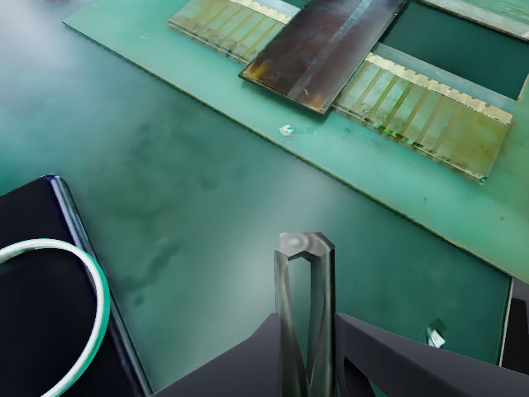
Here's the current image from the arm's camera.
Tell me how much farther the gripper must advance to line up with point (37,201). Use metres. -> approx. 0.09 metres
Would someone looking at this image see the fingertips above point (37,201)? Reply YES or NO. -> NO
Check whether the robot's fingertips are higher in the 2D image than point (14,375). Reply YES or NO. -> YES
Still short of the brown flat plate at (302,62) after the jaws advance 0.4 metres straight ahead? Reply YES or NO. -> NO
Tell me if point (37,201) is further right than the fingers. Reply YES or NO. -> NO
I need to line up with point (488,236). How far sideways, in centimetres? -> 12 centimetres right
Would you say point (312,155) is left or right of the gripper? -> right
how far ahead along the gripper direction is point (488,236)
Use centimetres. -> approx. 8 centimetres
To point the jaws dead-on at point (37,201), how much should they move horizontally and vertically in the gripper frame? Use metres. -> 0.15 metres left, 0.03 metres up
